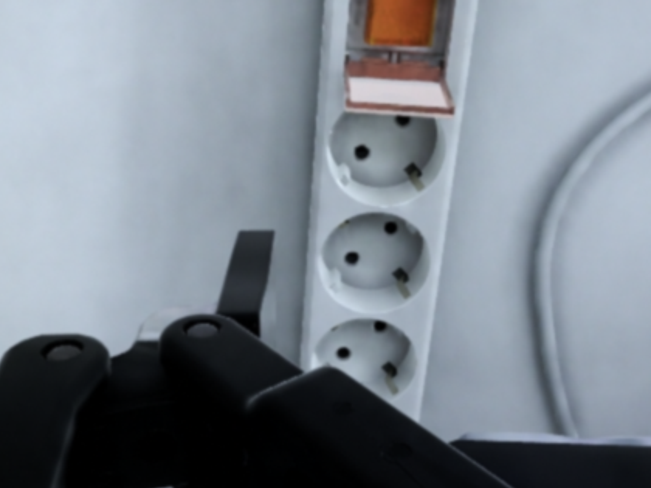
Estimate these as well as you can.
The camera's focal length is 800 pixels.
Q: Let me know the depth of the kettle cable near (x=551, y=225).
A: approximately 0.317 m
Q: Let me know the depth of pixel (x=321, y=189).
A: approximately 0.274 m
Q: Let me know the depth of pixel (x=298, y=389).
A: approximately 0.094 m
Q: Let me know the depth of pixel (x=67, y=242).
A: approximately 0.326 m
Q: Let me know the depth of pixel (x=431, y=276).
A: approximately 0.287 m
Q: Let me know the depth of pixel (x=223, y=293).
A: approximately 0.129 m
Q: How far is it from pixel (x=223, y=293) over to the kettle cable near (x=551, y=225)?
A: approximately 0.216 m
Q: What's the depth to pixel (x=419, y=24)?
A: approximately 0.257 m
